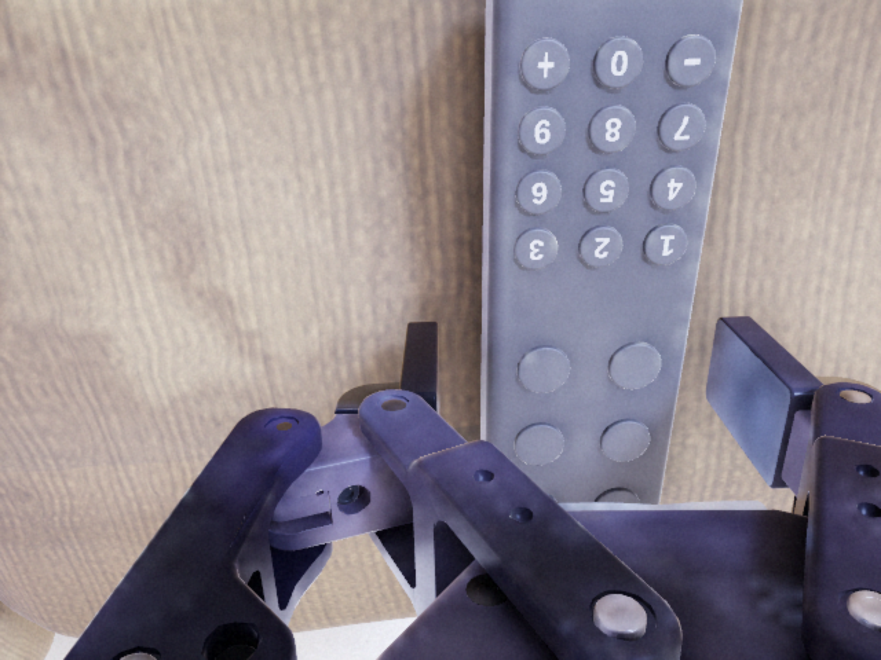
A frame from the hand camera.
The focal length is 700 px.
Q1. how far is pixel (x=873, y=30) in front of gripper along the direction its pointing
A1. Roughly 0.010 metres.

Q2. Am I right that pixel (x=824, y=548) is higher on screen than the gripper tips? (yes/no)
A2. No.

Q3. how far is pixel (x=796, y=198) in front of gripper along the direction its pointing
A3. Roughly 0.012 metres.

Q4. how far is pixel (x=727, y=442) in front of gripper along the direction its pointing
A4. Roughly 0.011 metres.

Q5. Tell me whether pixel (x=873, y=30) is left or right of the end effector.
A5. Right.

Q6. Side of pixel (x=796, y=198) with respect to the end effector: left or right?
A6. Right.

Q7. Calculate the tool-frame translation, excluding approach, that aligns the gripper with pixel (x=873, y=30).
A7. Right by 0.062 metres and up by 0.070 metres.

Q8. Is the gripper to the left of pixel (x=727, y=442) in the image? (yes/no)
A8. Yes.

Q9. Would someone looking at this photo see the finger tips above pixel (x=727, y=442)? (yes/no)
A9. Yes.

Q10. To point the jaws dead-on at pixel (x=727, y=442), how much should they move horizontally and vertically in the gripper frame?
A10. Right by 0.048 metres and down by 0.034 metres.

